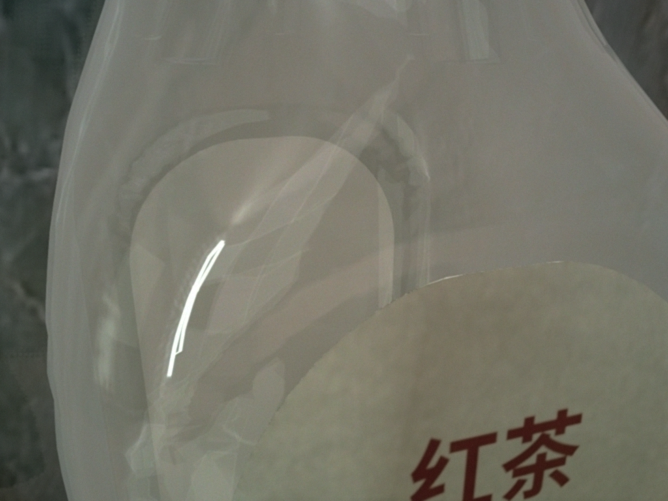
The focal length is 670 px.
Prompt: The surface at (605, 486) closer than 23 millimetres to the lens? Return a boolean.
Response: False

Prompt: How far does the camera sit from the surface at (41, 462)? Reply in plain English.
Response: 102 millimetres from the camera.

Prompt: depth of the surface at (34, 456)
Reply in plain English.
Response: It's about 101 millimetres away.

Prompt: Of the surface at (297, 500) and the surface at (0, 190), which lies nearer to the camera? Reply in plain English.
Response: The surface at (297, 500).

